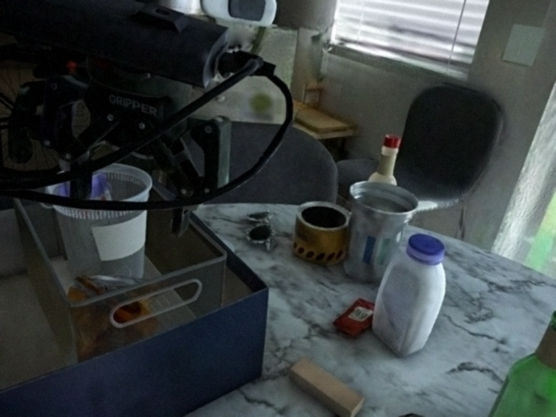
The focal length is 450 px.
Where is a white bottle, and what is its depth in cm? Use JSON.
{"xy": [409, 297], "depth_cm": 47.9}
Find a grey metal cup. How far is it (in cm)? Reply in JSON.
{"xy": [371, 203], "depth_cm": 65.4}
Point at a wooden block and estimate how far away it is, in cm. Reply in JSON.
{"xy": [305, 373], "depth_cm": 45.9}
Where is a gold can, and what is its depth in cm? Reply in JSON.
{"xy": [313, 235], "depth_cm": 64.4}
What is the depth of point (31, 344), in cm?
47.5
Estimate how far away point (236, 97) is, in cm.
196.6
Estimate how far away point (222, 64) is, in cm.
23.0
